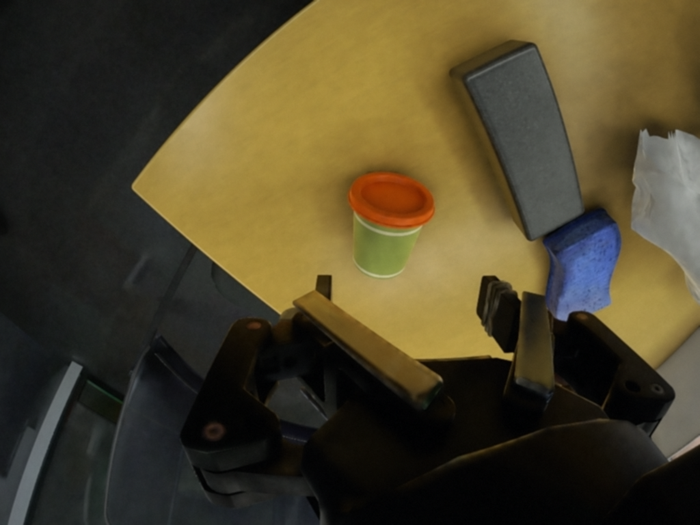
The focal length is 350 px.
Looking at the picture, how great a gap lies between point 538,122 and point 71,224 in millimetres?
1813

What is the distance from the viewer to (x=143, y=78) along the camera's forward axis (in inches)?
37.78

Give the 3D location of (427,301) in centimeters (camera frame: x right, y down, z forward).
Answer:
(6.6, 3.4, 28.9)

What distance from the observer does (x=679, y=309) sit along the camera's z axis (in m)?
0.339

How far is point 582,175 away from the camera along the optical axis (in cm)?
21.9

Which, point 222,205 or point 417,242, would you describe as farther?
point 417,242

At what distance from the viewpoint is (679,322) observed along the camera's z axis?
1.181 ft

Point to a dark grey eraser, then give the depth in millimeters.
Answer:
(532,178), 187 millimeters

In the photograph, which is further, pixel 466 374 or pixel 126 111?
pixel 126 111

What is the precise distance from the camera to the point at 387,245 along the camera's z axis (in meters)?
0.198

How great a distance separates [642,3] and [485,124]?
177 millimetres

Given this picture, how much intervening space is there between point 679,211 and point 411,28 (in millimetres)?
203

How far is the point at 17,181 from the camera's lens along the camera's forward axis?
109.4cm

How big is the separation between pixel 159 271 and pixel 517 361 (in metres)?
1.675

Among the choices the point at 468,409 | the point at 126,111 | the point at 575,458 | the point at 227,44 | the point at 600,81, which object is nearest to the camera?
the point at 575,458

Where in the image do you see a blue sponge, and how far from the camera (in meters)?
(586, 241), 0.227 meters

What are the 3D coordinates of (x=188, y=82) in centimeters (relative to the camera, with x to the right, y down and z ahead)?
(-55.9, -62.3, 99.6)

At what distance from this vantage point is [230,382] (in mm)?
84

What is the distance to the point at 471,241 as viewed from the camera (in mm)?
253
